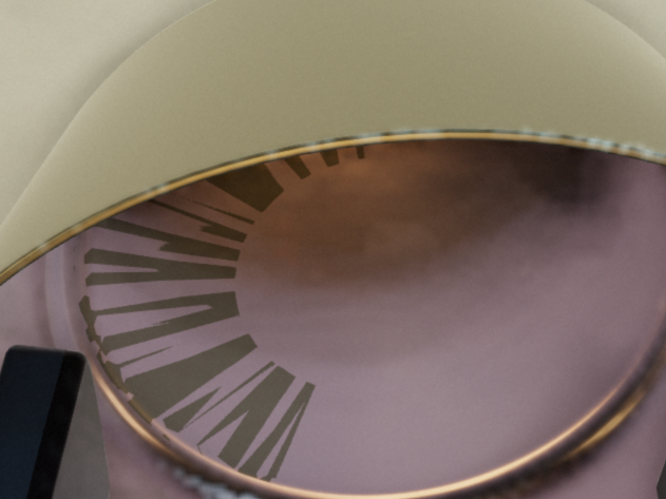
What's the distance from my viewpoint to the surface at (247, 298)?
about 12.2 cm
How far into the scene is the surface at (359, 81), counting from the camera?
about 6.7 cm
What's the camera depth reading for the surface at (350, 361)?
about 12.8 cm
what depth is the surface at (277, 420) at
about 13.3 cm
